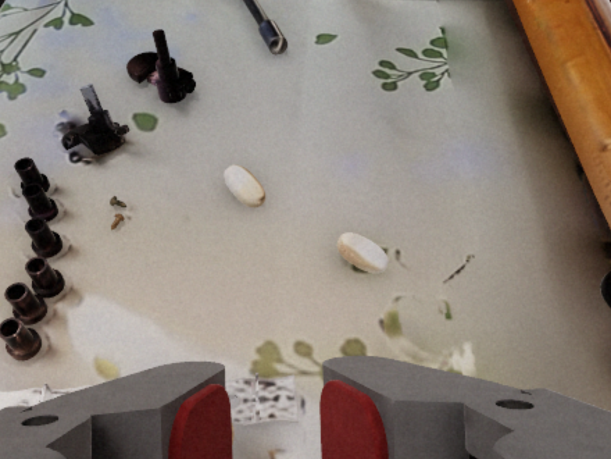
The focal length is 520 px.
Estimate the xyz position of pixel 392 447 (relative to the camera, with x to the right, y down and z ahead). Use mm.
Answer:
(16, 41, 99)

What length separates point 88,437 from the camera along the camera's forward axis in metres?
0.084

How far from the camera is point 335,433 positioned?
0.391 feet

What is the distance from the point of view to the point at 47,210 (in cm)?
20.5

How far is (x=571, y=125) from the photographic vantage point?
0.247 m

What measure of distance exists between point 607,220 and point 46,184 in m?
0.231

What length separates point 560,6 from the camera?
10.89 inches

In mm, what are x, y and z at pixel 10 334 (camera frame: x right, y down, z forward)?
(-100, 36, 169)

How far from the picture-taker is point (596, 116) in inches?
9.32

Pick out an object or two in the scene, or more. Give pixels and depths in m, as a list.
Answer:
- black bushing [42, 235]: 0.189 m
- silver tuner plate [274, 405]: 0.168 m
- black tuning peg [172, 86]: 0.244 m

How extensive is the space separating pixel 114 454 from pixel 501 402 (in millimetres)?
70

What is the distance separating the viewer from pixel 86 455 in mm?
83

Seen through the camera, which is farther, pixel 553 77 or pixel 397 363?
pixel 553 77

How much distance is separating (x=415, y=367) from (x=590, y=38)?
21.0cm

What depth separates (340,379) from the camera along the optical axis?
122 mm

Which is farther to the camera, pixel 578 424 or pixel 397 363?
pixel 397 363

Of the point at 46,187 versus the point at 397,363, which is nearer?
the point at 397,363

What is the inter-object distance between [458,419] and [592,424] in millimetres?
23
